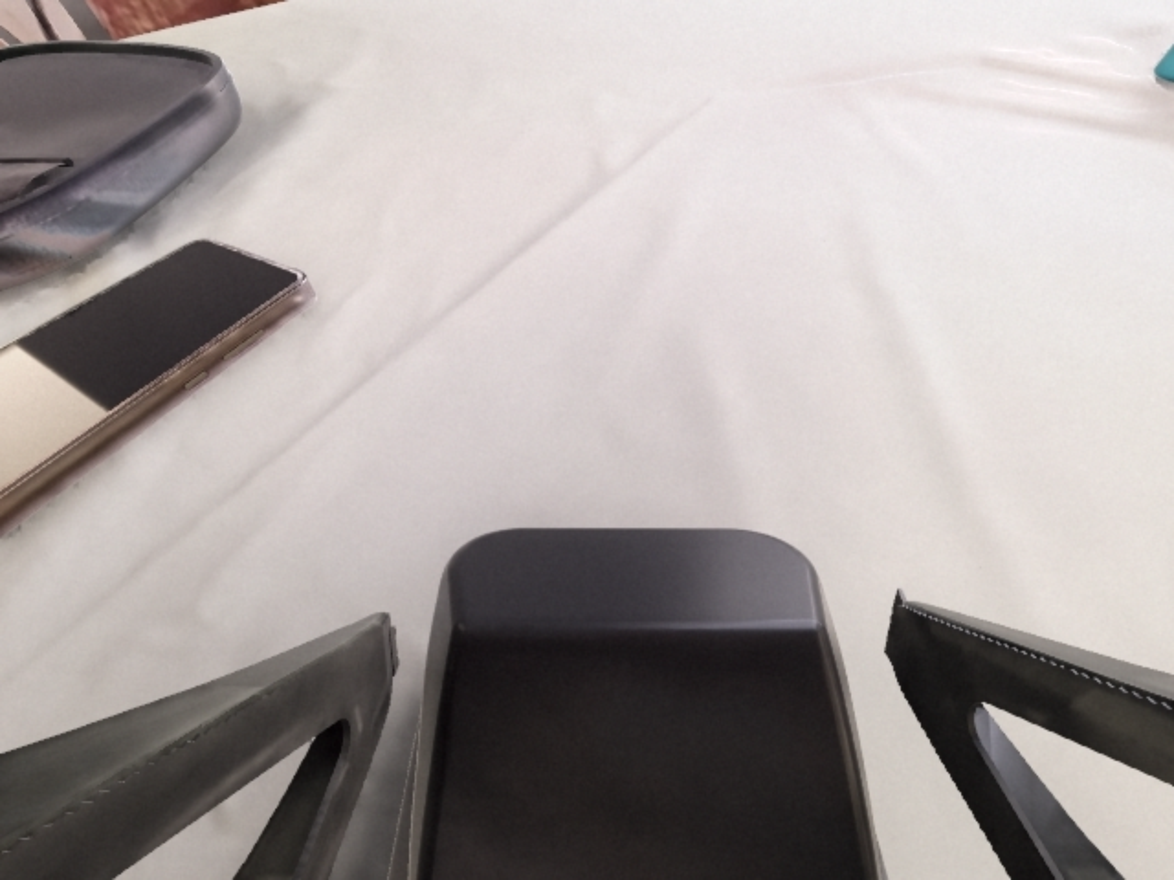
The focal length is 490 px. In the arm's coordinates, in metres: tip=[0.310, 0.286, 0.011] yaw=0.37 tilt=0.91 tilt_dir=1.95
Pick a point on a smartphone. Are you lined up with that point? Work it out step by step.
Smartphone: pixel (173, 329)
Going straight down, the gripper lands at: (636, 664)
Error right in the image: about -0.192 m
Error up in the image: about 0.141 m
Image right, in the arm's axes = (cos(yaw), sin(yaw)) = (cos(0.37), sin(0.37)) = (0.932, 0.362)
Image up, in the arm's axes = (-sin(yaw), cos(yaw)) = (-0.362, 0.932)
Move = error right * image right + error up * image up = -0.192 * (0.932, 0.362) + 0.141 * (-0.362, 0.932) = (-0.230, 0.062) m
New position = tip + move = (0.310, 0.286) + (-0.230, 0.062) = (0.080, 0.348) m
Distance to move = sqrt((-0.230)^2 + 0.062^2) = 0.238 m
Lined up (within 0.02 m)? 0.238 >= 0.02, so no
